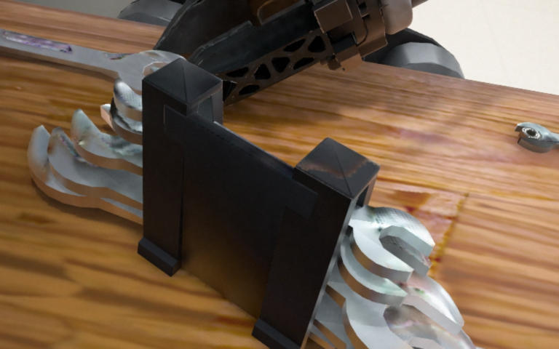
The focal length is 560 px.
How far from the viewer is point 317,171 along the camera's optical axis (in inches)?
5.20

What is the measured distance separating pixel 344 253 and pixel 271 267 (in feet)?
0.085

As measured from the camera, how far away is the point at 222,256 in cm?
17.2

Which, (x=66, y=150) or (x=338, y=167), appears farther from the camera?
(x=66, y=150)

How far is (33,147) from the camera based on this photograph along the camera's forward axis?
20.9cm

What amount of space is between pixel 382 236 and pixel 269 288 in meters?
0.040

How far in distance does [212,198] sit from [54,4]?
120.2 cm

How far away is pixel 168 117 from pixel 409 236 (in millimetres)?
71

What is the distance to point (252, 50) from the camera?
0.755 ft

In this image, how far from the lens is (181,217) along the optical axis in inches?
6.82

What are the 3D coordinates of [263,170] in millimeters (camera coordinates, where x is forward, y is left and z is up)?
(139, 4, 1)

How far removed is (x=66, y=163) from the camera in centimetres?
19.4

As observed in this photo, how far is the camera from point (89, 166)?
0.639 ft

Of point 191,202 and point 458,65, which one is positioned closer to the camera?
point 191,202

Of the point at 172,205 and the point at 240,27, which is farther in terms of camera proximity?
the point at 240,27

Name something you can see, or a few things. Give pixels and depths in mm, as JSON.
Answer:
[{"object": "nut", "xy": [525, 134], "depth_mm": 270}]

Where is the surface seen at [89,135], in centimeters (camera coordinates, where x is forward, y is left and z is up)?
(18.2, 6.2, 1.3)

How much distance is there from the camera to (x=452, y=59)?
1.584 feet
